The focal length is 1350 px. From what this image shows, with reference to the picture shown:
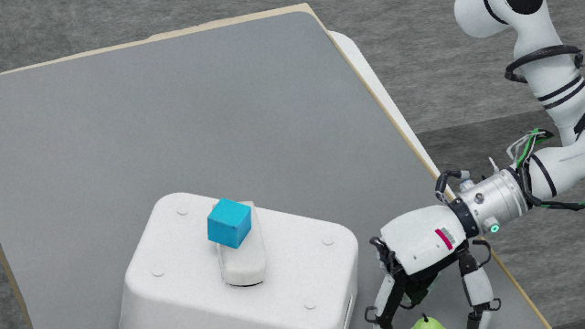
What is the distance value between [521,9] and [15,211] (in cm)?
71.1

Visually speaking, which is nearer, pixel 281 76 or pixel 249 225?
pixel 249 225

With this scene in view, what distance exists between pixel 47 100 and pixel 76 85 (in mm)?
54

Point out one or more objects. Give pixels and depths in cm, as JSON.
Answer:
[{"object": "blackboard eraser", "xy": [244, 271], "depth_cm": 156.5}, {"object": "blue cube", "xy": [225, 224], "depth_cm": 156.2}]

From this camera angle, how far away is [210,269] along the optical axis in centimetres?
160.3

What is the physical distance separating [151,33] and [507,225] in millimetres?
1036

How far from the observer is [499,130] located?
3205mm

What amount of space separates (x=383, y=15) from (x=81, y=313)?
200.5 cm

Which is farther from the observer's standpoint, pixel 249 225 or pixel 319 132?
pixel 319 132

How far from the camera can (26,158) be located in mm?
1856

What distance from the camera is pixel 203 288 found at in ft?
5.183

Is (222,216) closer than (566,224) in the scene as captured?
Yes

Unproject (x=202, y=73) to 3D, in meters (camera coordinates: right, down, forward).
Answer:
(-0.135, -0.137, 2.024)

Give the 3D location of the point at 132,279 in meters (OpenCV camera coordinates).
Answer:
(-0.187, 0.135, 1.582)

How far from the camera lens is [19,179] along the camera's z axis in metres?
1.824

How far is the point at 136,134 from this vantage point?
191.0 cm

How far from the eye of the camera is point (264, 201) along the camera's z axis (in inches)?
72.01

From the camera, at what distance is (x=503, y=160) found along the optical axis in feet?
10.254
